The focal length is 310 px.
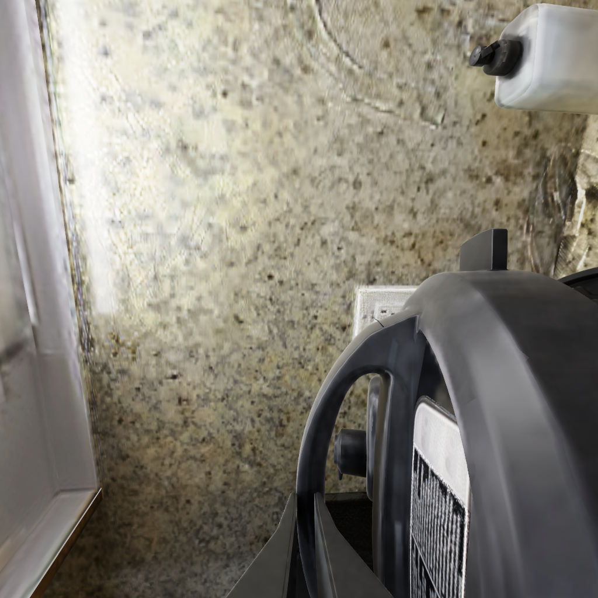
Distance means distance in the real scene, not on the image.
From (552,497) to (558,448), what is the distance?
10 mm

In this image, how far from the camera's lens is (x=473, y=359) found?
93mm

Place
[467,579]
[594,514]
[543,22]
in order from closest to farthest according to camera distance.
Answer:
[594,514] → [467,579] → [543,22]

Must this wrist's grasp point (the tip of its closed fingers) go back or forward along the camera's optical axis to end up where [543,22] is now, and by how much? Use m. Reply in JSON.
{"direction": "forward", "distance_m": 0.077}

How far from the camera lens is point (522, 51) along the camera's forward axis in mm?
234

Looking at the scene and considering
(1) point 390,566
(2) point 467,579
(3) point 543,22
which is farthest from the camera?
(3) point 543,22

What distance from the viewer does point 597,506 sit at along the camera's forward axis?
6.1 cm

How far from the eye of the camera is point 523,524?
6.7 cm

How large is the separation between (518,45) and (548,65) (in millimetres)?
27

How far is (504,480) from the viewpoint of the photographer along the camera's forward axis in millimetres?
73

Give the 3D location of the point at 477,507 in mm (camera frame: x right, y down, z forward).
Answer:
(46, 53, 79)

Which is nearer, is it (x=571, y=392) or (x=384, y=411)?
(x=571, y=392)

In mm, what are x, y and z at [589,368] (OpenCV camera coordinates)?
(72, 17, 77)

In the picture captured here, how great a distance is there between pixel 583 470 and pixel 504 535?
0.02 metres

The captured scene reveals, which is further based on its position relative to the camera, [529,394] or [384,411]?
[384,411]

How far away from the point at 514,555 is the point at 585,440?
0.096 ft

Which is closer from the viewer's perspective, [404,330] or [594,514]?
[594,514]

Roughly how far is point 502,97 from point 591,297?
18.9 centimetres

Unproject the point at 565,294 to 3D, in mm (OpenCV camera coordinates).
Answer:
(88, -2, 103)

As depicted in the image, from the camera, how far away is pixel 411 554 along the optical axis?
132 millimetres

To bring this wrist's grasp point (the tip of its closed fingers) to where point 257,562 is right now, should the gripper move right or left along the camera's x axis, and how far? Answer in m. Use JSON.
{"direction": "left", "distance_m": 0.017}

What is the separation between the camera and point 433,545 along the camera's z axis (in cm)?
10.8

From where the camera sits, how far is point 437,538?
4.16 inches

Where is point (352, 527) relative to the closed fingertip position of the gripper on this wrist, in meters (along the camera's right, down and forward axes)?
(0.062, 0.179, 0.228)

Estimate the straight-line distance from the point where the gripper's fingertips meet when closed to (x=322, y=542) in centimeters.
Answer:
3.5

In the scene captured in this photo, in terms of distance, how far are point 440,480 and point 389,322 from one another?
0.215 ft

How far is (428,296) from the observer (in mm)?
137
